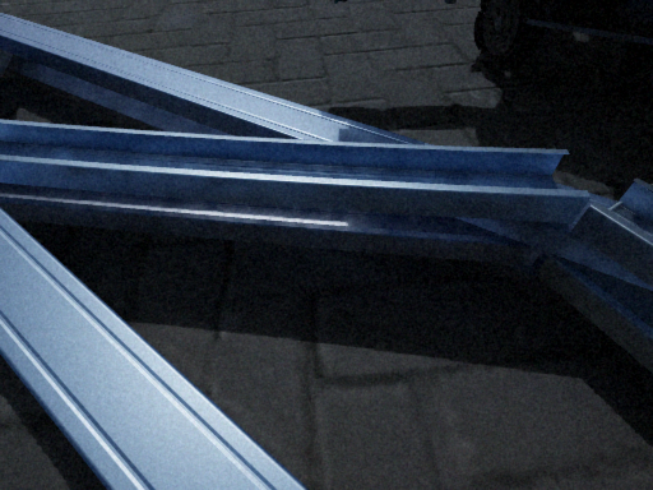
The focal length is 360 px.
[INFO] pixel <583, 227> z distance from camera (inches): 13.1
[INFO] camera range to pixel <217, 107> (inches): 19.9
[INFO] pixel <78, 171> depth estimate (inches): 14.9
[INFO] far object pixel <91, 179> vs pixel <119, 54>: pixel <119, 54>
